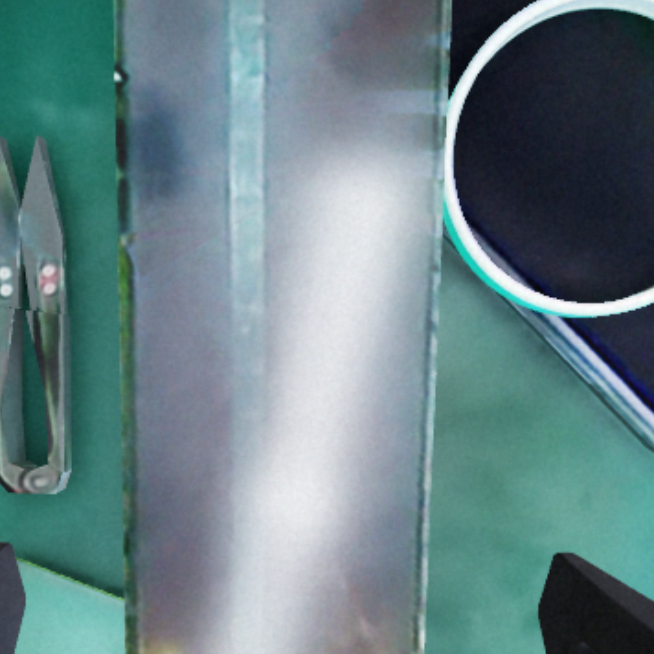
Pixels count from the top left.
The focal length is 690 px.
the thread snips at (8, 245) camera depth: 0.200 meters.
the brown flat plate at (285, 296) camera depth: 0.154 meters.
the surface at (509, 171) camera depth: 0.205 meters.
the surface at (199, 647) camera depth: 0.147 meters.
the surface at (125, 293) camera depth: 0.152 meters.
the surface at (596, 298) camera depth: 0.205 meters.
